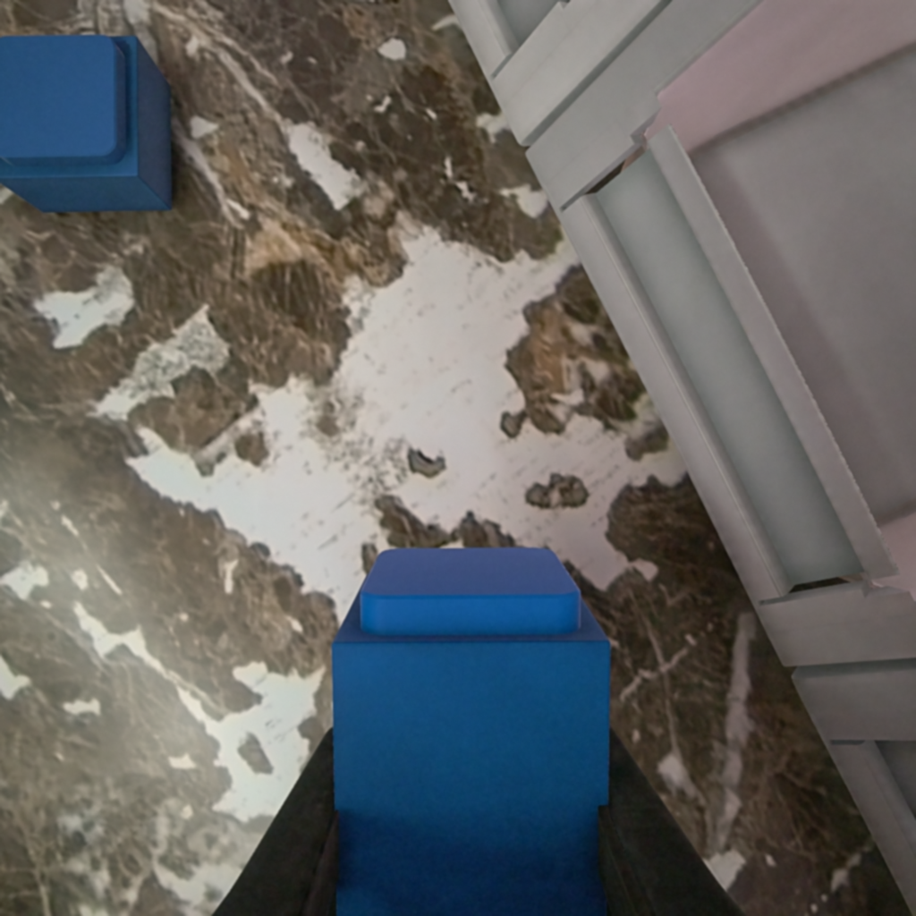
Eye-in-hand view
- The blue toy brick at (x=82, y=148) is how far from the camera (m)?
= 0.148
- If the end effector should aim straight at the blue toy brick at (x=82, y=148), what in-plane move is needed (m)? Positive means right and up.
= [-0.081, 0.073]
